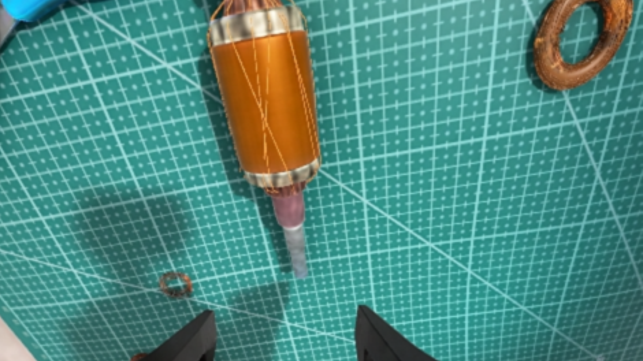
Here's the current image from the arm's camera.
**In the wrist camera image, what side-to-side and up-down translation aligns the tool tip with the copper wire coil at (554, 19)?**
right by 9.5 cm, then up by 9.7 cm

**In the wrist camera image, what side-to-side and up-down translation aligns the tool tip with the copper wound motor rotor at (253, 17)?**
left by 0.9 cm, then up by 9.4 cm

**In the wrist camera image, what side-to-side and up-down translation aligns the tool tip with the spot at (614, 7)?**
right by 11.6 cm, then up by 10.0 cm

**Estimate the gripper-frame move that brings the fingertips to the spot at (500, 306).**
right by 12.0 cm, then down by 4.1 cm, then forward by 5.6 cm

